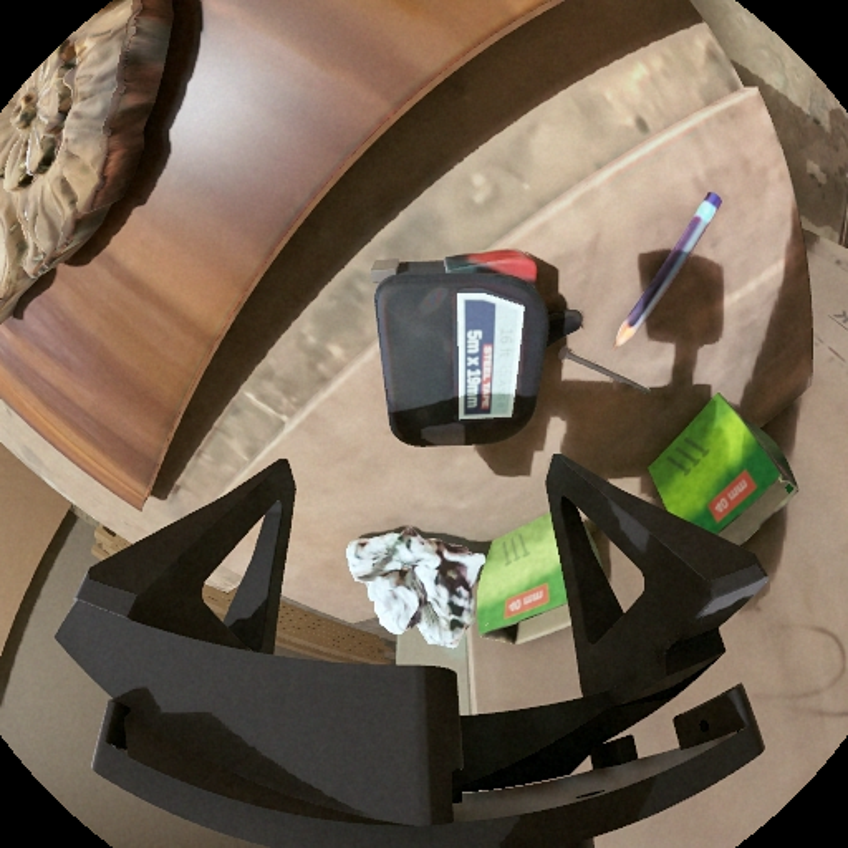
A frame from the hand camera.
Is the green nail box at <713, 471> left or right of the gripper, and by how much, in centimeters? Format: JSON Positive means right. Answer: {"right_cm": 17.9}
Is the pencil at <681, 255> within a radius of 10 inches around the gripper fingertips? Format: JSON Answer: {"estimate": true}
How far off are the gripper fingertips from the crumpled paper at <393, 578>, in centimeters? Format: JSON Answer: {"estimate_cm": 16.3}
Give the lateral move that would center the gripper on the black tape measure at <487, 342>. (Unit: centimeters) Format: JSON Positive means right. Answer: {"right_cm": 2.6}
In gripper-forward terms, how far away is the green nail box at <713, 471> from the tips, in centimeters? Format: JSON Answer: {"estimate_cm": 3.2}
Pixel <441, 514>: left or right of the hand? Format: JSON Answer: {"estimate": "right"}
